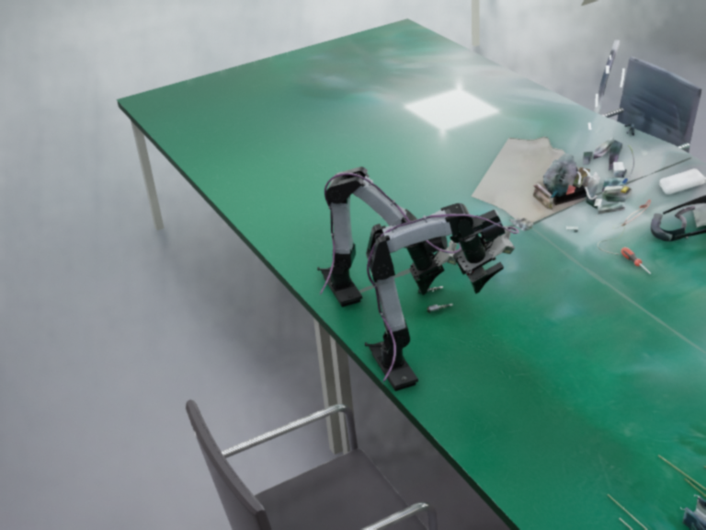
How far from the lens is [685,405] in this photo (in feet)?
8.886

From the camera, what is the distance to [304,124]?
438.8 cm

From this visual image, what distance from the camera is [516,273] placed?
129.79 inches

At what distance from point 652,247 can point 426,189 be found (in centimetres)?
90.6

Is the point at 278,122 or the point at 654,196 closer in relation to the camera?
the point at 654,196

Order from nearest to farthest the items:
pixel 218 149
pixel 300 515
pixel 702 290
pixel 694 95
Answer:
pixel 300 515
pixel 702 290
pixel 694 95
pixel 218 149

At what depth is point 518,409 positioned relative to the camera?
2745 mm

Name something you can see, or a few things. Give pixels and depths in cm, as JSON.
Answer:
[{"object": "white power bank", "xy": [685, 177], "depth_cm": 368.9}, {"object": "black headset", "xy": [701, 221], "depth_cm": 345.7}]

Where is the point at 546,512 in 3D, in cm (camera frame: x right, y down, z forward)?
(48.2, 61.8, 243.0)

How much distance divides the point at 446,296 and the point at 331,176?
0.967 meters

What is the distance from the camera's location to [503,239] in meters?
2.765

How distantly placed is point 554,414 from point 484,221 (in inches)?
22.62

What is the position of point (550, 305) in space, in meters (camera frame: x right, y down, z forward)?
(0.634, 0.132, 3.133)

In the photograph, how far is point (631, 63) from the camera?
425.6cm

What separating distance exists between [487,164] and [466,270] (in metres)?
1.278

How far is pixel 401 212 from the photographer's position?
3.054 meters

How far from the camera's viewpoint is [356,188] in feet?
9.855

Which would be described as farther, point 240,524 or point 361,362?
point 361,362
